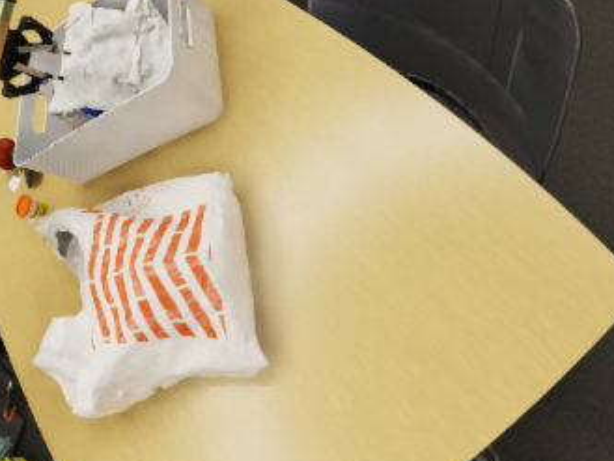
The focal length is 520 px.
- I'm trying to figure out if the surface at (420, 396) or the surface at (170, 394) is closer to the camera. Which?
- The closer one is the surface at (420, 396).
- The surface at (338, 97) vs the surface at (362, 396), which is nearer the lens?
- It's the surface at (362, 396).
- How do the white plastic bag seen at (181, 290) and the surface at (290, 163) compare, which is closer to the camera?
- The white plastic bag seen at (181, 290), I think.
